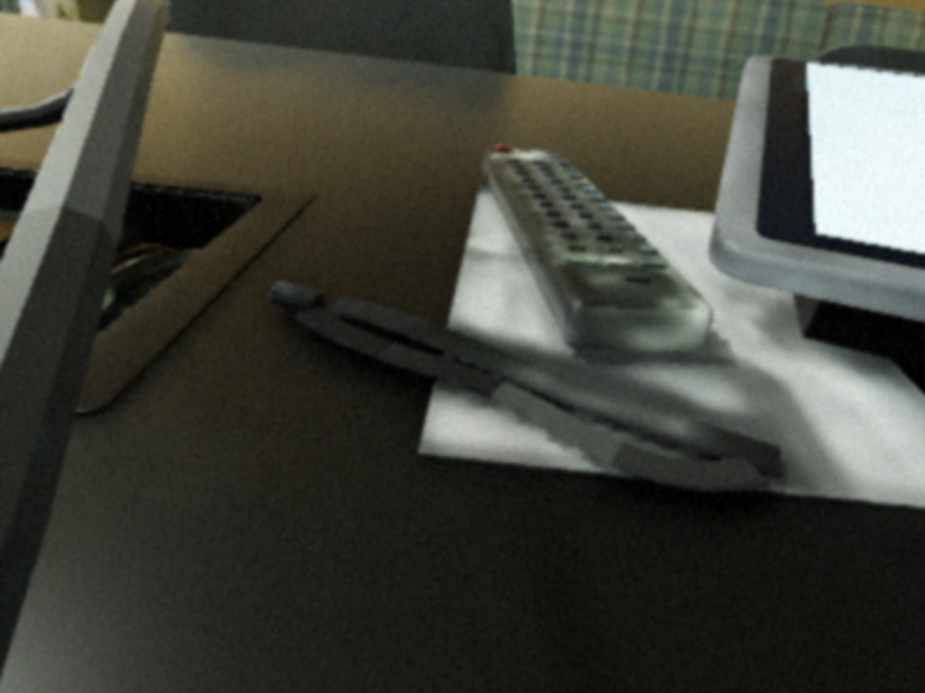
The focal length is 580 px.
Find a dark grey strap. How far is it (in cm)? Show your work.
Location: (477, 380)
Edge pixels: (272, 301), (745, 490)
Size in the image = √((745 - 272)² + (490 - 301)²) = 509 px
Real size ≈ 13.6 cm
Distance = focal length × real size / size in the image = 580 × 13.6 / 509 = 15.5 cm
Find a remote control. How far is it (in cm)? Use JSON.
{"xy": [637, 291], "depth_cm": 16.8}
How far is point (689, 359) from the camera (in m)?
0.173
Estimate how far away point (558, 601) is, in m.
0.102
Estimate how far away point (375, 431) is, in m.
0.135
